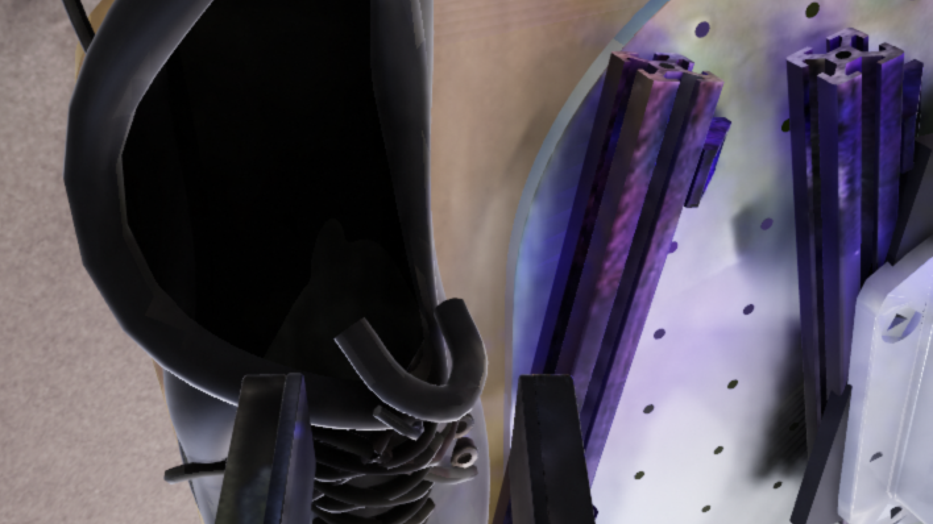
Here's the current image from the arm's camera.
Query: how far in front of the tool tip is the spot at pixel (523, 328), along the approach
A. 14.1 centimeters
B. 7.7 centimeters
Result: A.
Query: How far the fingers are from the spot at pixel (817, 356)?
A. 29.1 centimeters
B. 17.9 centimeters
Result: A.
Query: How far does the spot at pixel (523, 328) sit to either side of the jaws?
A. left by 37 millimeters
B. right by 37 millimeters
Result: B.
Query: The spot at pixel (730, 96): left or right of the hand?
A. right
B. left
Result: A.
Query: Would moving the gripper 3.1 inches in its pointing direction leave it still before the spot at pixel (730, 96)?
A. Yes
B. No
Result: A.
